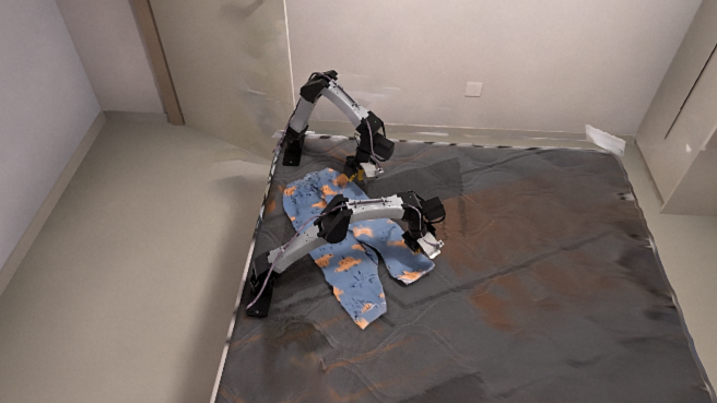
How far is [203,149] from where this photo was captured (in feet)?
9.986

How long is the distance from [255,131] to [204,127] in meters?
0.402

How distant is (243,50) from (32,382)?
164.5 centimetres

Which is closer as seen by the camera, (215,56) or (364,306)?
(364,306)

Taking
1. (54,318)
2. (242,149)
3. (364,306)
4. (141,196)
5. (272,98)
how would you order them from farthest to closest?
(242,149) > (141,196) > (272,98) > (54,318) > (364,306)

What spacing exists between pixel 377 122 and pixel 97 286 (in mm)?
1488

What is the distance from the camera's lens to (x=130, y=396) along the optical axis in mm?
2065

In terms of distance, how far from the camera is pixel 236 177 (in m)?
2.891

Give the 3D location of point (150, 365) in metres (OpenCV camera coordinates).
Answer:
(-0.836, 0.659, 2.154)

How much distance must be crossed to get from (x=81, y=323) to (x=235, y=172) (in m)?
1.063

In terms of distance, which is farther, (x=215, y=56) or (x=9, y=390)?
(x=215, y=56)

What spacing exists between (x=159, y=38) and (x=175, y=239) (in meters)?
1.056

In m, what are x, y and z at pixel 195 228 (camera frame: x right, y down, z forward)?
(-0.804, 0.134, 2.642)

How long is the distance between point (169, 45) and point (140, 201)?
818 millimetres

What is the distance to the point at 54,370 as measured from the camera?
213.5 cm

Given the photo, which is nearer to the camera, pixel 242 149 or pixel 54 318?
pixel 54 318

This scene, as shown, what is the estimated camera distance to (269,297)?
1.741m

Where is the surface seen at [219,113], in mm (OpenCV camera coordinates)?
(-759, -483, 2925)

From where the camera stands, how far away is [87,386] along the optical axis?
2.093 meters

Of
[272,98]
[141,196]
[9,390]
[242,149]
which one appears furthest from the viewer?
[242,149]

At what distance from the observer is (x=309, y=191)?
207.0 cm

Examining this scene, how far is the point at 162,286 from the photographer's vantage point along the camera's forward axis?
2410 millimetres

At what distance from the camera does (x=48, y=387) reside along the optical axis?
208.9 centimetres
